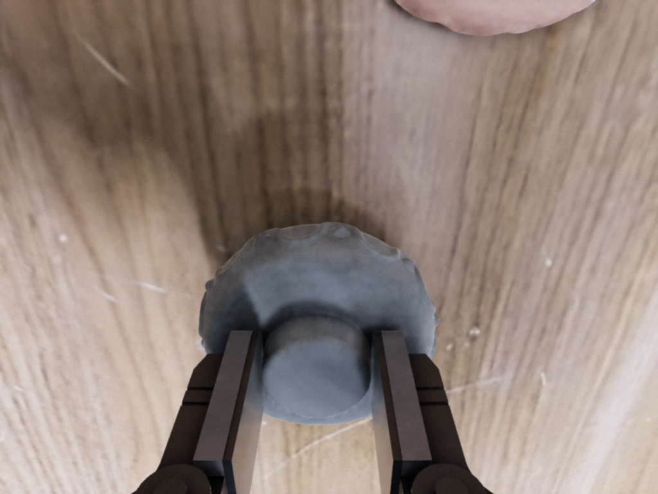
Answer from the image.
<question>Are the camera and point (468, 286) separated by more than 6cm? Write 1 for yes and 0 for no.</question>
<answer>1</answer>
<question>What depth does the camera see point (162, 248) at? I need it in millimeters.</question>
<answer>around 152mm</answer>
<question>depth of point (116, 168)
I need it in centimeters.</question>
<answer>around 13.9cm</answer>
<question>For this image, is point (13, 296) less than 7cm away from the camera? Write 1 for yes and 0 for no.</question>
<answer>0</answer>
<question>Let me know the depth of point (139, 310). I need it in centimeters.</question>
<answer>around 16.4cm</answer>
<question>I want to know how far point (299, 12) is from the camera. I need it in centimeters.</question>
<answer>around 11.9cm</answer>
